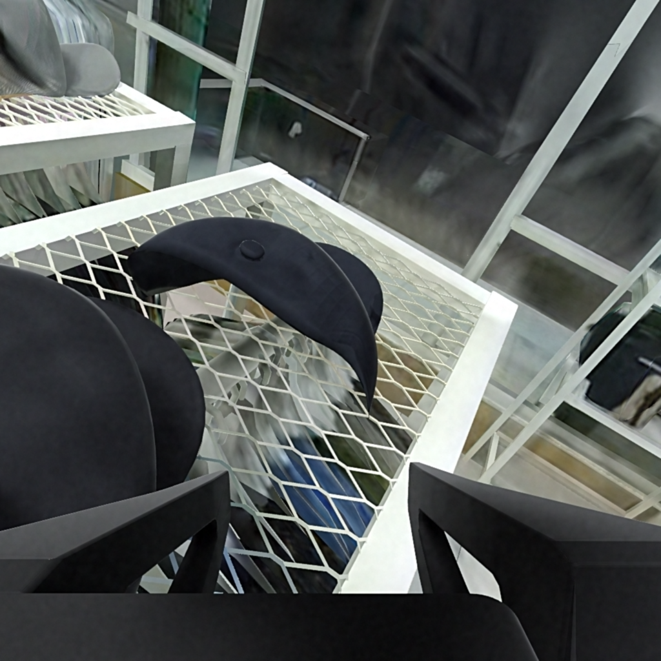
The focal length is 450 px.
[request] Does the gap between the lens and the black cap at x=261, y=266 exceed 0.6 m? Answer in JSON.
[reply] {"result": false}
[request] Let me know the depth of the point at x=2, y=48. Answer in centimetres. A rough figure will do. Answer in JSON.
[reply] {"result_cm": 49}
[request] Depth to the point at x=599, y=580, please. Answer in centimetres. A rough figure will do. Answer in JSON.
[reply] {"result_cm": 5}
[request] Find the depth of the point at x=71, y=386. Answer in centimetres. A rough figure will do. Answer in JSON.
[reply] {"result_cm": 17}
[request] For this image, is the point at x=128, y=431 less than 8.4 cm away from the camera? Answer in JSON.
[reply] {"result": false}
